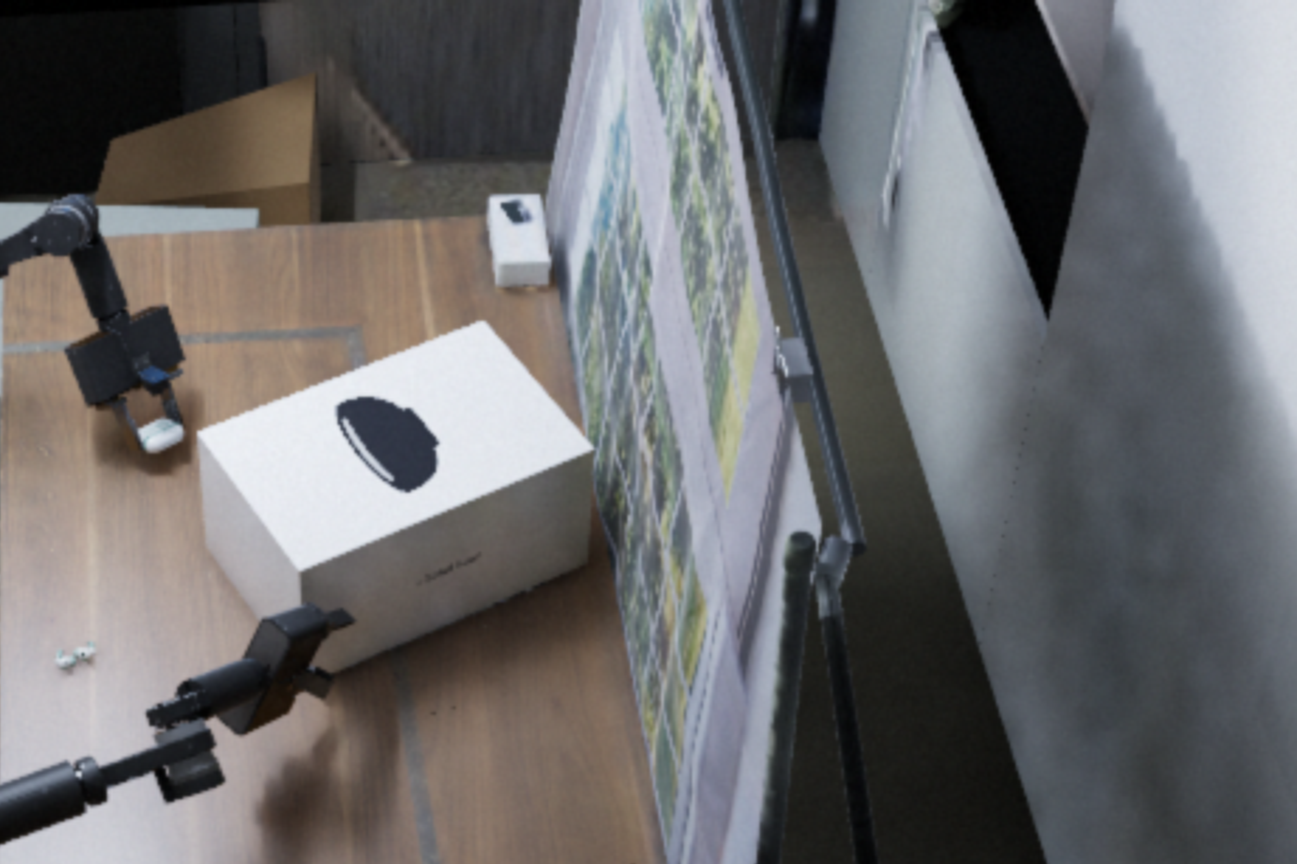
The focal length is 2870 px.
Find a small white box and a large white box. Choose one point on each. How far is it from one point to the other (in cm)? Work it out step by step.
Small white box: pixel (516, 240), depth ≈ 384.3 cm
Large white box: pixel (389, 516), depth ≈ 328.0 cm
Gap in the image plane ≈ 40.8 cm
Depth gap = 384.3 - 328.0 = 56.3 cm
Total distance = √(gap in the image plane² + depth gap²) = √(40.8² + 56.3²) = 69.5 cm
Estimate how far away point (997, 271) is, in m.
4.303
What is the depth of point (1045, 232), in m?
4.355
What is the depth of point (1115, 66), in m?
3.683
